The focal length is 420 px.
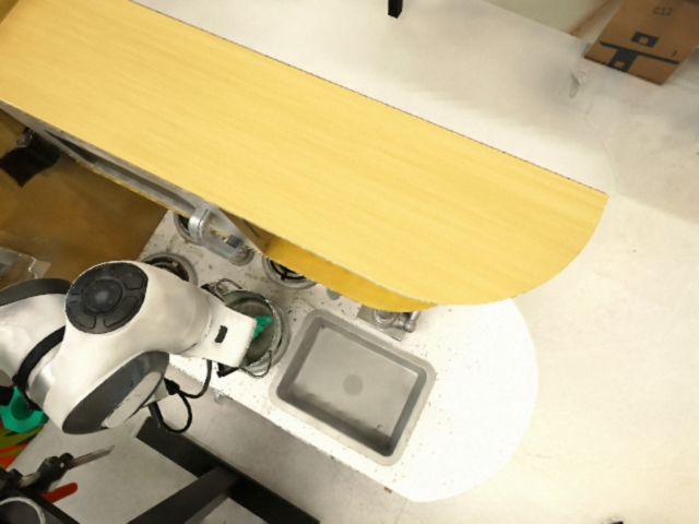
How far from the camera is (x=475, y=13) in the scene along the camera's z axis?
157.1 centimetres

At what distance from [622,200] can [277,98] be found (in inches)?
53.23

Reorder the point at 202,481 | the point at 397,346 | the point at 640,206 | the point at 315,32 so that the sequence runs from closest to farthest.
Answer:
the point at 397,346 → the point at 202,481 → the point at 640,206 → the point at 315,32

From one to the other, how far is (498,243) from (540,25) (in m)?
1.570

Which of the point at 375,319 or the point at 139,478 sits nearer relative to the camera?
the point at 375,319

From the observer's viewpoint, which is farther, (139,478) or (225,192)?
(139,478)

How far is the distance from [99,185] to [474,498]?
3.941ft

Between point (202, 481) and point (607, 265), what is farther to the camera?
point (607, 265)

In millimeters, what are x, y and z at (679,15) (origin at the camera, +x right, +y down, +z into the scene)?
(952, -710, 1214)

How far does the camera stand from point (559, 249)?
1.128 feet

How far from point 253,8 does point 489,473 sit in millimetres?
1754

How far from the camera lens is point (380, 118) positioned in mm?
385

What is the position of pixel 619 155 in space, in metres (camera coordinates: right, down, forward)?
(0.897, -0.353, 1.398)

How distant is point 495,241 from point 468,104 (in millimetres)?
1289

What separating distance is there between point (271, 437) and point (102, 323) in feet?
3.325

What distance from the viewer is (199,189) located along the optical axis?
380 millimetres

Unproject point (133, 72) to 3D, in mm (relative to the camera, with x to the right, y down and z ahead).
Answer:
(-213, -187, 417)

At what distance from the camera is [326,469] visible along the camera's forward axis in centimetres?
122.9

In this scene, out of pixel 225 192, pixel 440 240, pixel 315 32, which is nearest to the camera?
pixel 440 240

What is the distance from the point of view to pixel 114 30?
0.431 m

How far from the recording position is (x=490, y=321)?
0.745m

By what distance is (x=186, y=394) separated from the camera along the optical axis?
0.566 metres

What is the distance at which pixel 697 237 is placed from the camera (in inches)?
51.80
